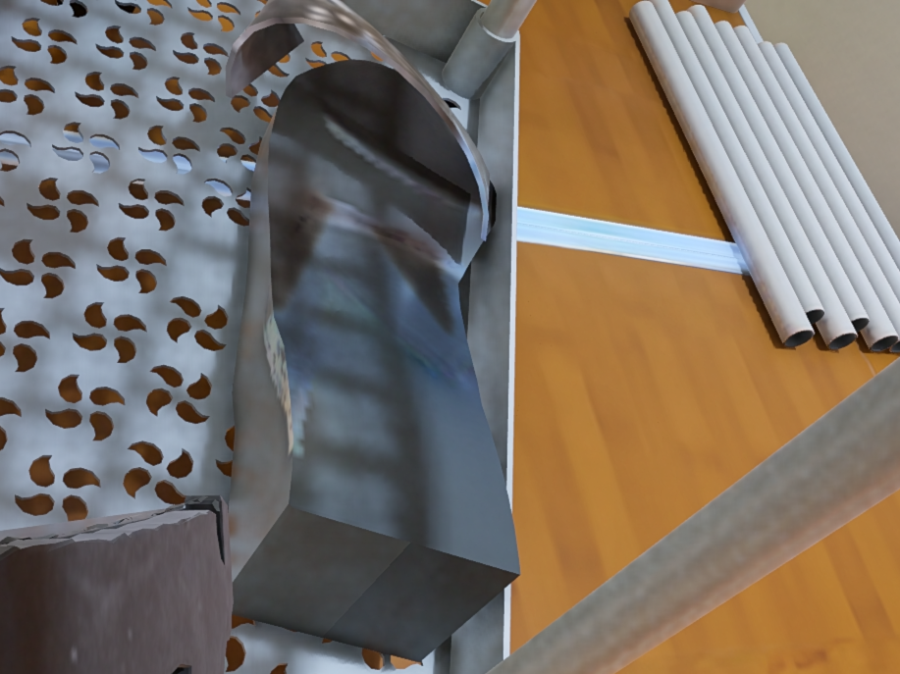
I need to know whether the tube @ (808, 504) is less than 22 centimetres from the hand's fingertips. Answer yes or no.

yes

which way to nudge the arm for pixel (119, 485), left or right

left

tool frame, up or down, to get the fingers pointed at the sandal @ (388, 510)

down

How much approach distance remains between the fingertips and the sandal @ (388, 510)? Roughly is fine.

16 centimetres

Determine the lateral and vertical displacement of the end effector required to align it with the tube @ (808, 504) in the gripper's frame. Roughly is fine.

4 centimetres to the right / 4 centimetres down

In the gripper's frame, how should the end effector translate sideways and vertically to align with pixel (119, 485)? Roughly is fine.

10 centimetres to the left / 9 centimetres down

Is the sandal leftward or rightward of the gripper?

left

